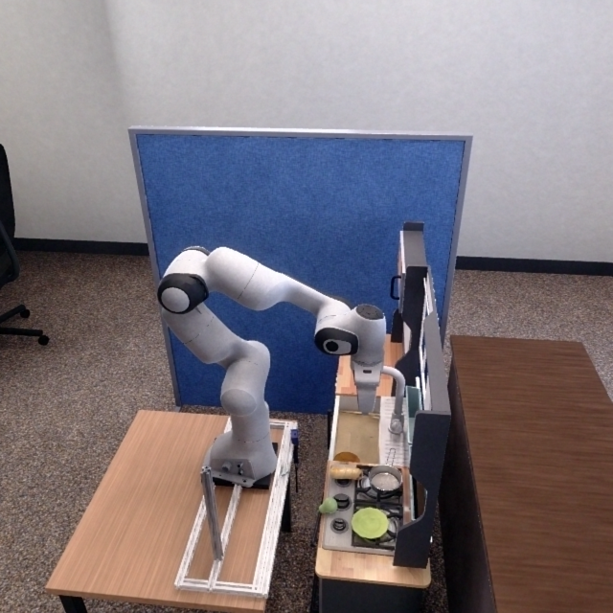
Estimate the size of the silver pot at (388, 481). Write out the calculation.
Physical size ≈ 9.5 cm
Opposite edges: (368, 478), (402, 478)
Size in pixels = 402 - 368 = 34 px
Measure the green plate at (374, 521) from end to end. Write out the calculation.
Physical size ≈ 9.9 cm
Opposite edges: (351, 522), (388, 522)
Size in pixels = 388 - 351 = 37 px
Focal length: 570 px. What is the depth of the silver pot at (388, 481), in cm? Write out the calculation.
Distance from the camera = focal length * physical size / size in pixels = 570 * 9.5 / 34 = 159.3 cm
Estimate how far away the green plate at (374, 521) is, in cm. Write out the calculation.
Distance from the camera = focal length * physical size / size in pixels = 570 * 9.9 / 37 = 152.5 cm
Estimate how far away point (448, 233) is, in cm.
212.5
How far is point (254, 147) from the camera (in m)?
2.04
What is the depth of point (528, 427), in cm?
167.5
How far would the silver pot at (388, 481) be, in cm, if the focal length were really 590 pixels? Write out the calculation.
Distance from the camera = focal length * physical size / size in pixels = 590 * 9.5 / 34 = 164.9 cm
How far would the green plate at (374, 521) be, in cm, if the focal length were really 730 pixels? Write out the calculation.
Distance from the camera = focal length * physical size / size in pixels = 730 * 9.9 / 37 = 195.3 cm
